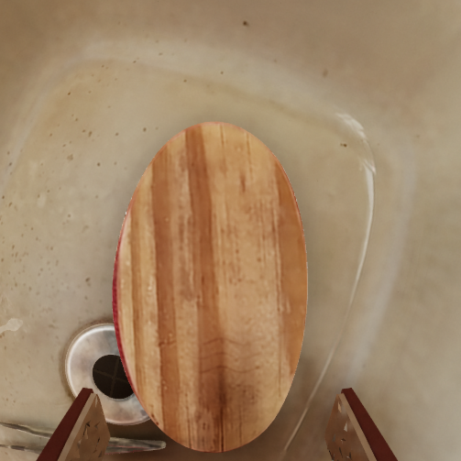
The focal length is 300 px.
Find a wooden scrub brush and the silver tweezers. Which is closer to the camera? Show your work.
Wooden scrub brush: at (200, 386), depth ≈ 10.6 cm
Silver tweezers: at (115, 442), depth ≈ 13.3 cm
Compare the depths: 10.6 < 13.3
Closer to the camera: wooden scrub brush
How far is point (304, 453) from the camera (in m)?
0.137
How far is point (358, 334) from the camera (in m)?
0.141
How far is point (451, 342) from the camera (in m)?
0.099
